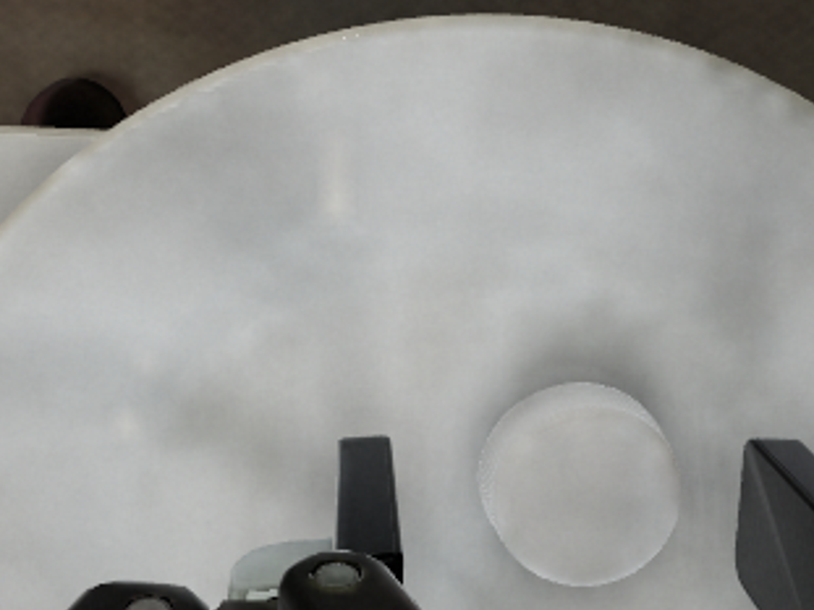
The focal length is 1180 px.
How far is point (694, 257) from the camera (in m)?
0.167
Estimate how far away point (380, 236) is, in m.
0.166
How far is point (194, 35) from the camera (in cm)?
89.8
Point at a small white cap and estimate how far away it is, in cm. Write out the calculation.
Location: (545, 485)
Edge pixels: (534, 393), (625, 575)
Size in the image = sqrt((625 - 534)^2 + (575 - 393)^2) = 203 px
Real size ≈ 3.0 cm
Depth = focal length * real size / size in the image = 1180 * 3.0 / 203 = 17.4 cm
